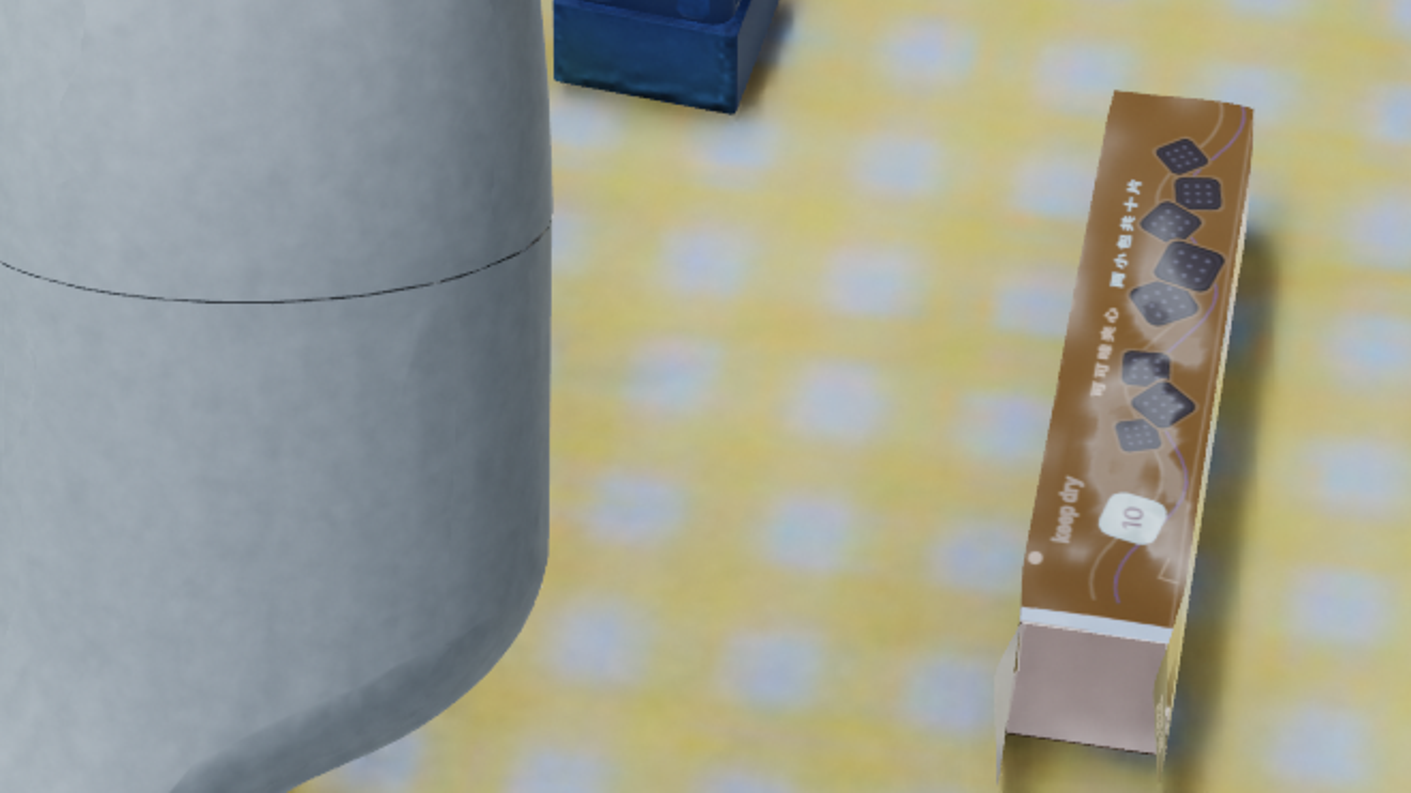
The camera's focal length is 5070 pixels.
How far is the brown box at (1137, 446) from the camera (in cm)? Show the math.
Physical size: about 5.0 cm
Endpoints: (1047, 433), (1210, 458)
Size in pixels = sqrt((1210 - 1047)^2 + (458 - 433)^2) = 165 px
Distance = focal length * physical size / size in pixels = 5070 * 5.0 / 165 = 153.6 cm
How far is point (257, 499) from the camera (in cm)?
90.4
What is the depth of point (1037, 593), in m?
1.49
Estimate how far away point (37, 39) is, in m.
0.90
